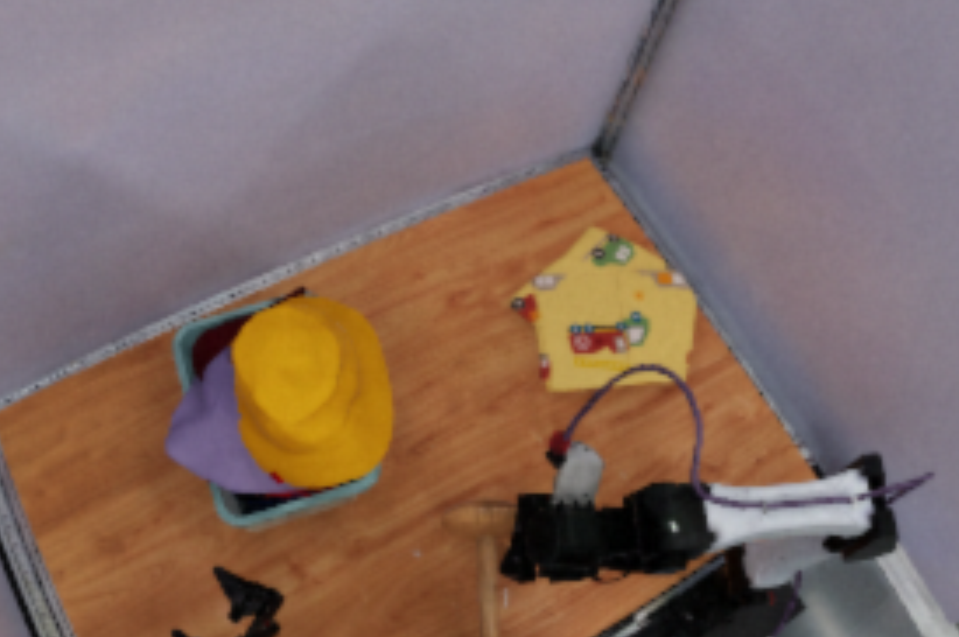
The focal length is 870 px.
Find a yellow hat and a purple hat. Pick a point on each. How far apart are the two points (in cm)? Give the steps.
Yellow hat: at (316, 348), depth: about 96.2 cm
Purple hat: at (218, 414), depth: about 100.9 cm
Offset in the image plane: about 15.8 cm
Depth offset = 100.9 - 96.2 = 4.7 cm
Total distance = sqrt(offset in the image plane^2 + depth offset^2) = sqrt(15.8^2 + 4.7^2) = 16.5 cm
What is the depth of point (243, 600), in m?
0.828
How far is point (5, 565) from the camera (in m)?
1.110
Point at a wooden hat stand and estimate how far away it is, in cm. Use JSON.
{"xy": [477, 530], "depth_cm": 111.5}
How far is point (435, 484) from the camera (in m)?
1.224
